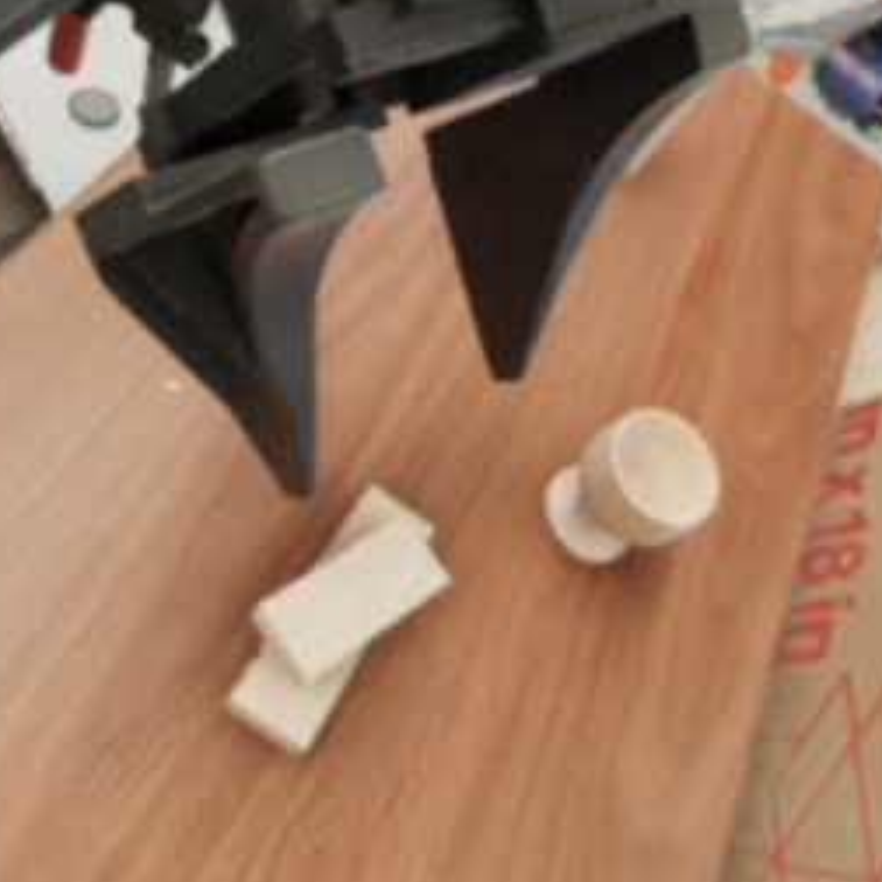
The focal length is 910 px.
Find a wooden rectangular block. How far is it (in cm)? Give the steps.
Position in the image: (327, 628)
Edges: (273, 651), (426, 545)
Size in pixels = √((426 - 273)² + (651 - 545)²) = 186 px
Physical size ≈ 6.1 cm
Depth = focal length · physical size / size in pixels = 910 · 6.1 / 186 = 29.8 cm
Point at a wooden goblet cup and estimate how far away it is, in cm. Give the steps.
Position in the image: (656, 449)
Edges: (557, 539), (703, 441)
Size in pixels = √((703 - 557)² + (539 - 441)²) = 176 px
Physical size ≈ 6.9 cm
Depth = focal length · physical size / size in pixels = 910 · 6.9 / 176 = 35.7 cm
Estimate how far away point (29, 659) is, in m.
0.277
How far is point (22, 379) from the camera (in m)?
0.312
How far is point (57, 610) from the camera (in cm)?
28.6
